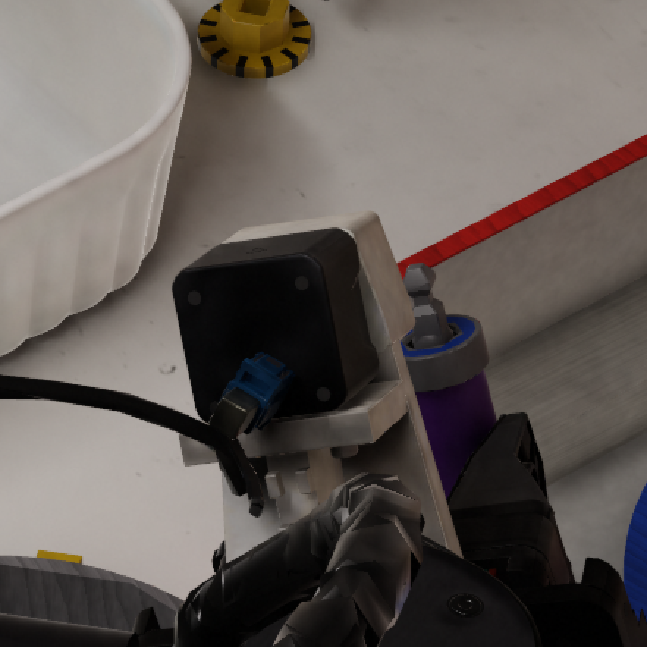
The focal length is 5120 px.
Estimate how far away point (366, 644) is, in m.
0.615
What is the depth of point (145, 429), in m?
1.324
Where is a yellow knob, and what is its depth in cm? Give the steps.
Location: (247, 40)
Opposite edges: (220, 3), (288, 71)
Apparent size = √((288 - 220)² + (71 - 3)²) = 96 px
True size ≈ 2.7 cm
Depth = focal length × true size / apparent size = 5120 × 2.7 / 96 = 144.0 cm
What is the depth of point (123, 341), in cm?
134.9
